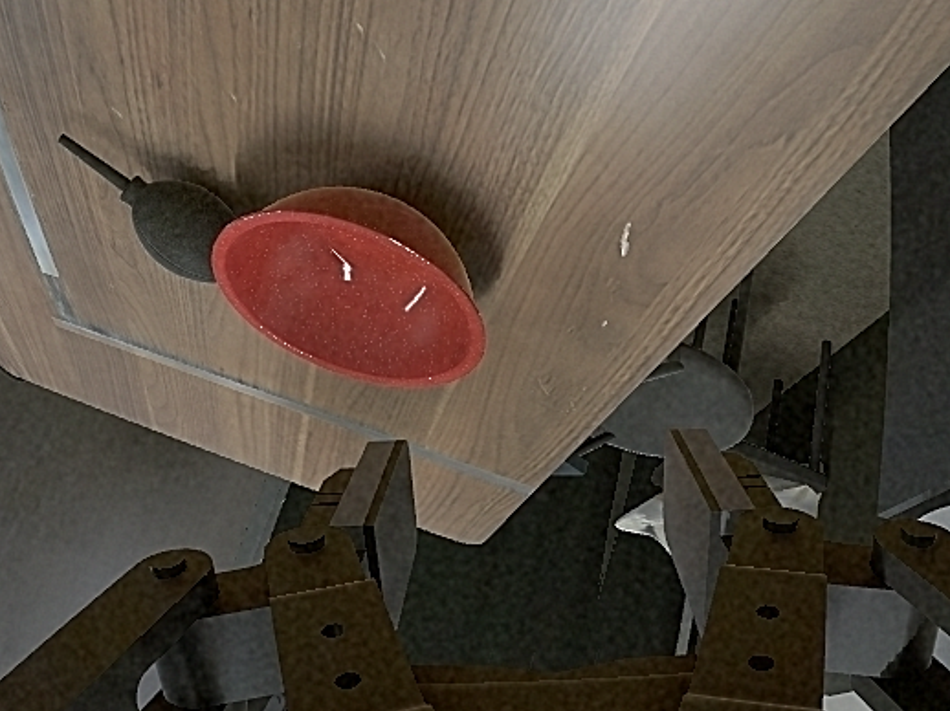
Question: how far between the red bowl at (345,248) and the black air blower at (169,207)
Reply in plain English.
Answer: The red bowl at (345,248) and the black air blower at (169,207) are 110 mm apart.

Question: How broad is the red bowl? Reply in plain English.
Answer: Side to side, the width of the red bowl is about 150 mm.

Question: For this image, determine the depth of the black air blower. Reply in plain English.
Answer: Along the camera's viewing axis, the black air blower is 448 mm out.

